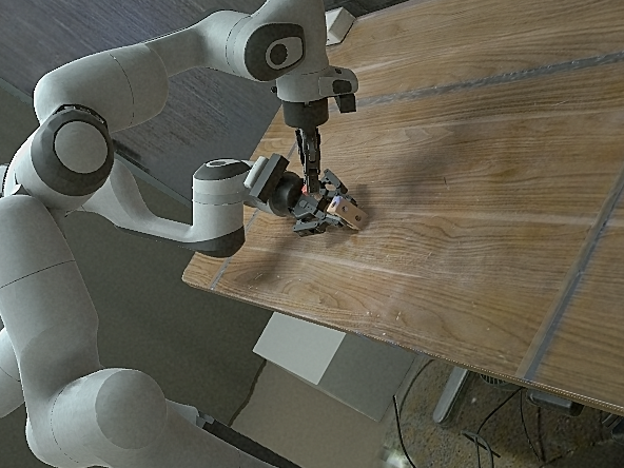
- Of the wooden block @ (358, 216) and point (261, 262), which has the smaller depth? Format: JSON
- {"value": "wooden block @ (358, 216)"}
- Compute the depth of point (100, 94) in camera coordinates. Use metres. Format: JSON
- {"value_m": 1.3}
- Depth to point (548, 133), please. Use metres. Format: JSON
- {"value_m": 1.4}
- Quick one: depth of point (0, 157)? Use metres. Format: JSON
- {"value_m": 3.2}
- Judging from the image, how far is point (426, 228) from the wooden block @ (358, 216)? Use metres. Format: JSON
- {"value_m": 0.2}
